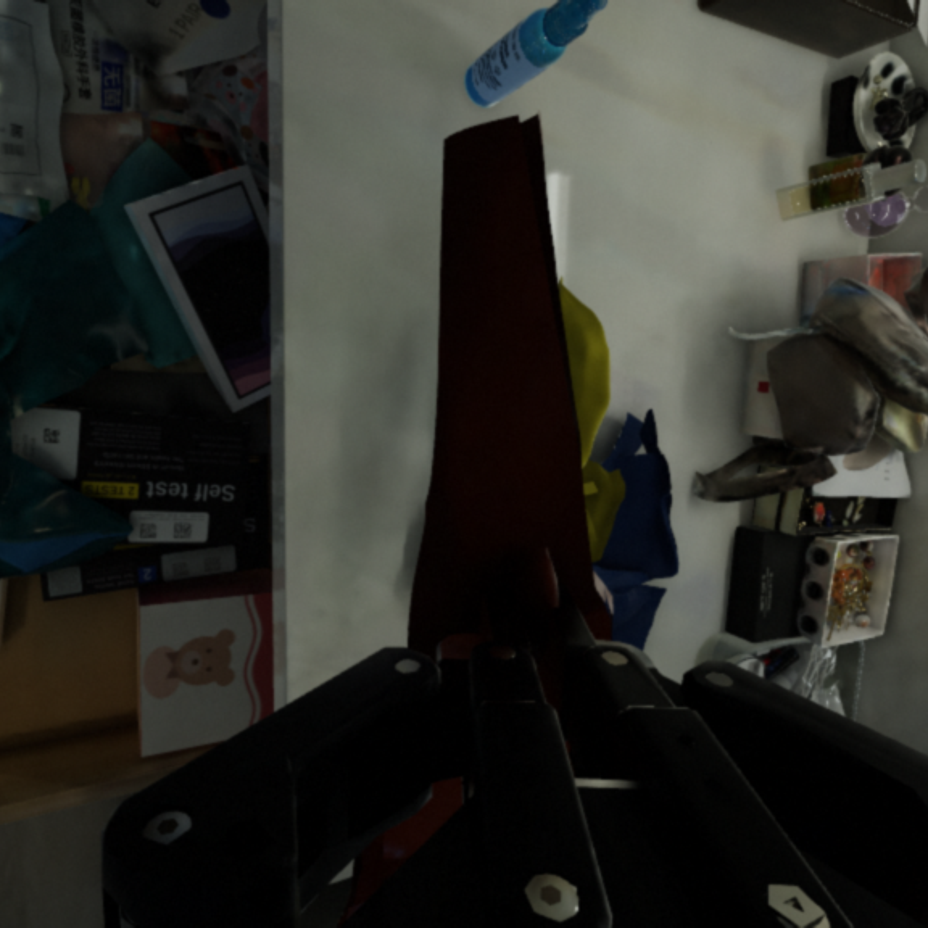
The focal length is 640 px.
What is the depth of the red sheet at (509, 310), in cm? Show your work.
Actual span ≈ 10.1 cm
Opposite edges: (509, 116), (509, 586)
Apparent span = 586 - 116 = 470 px
Depth = focal length · actual span / apparent span = 640 · 10.1 / 470 = 13.8 cm
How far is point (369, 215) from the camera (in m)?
0.436
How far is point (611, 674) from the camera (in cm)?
11.8
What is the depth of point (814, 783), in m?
0.103
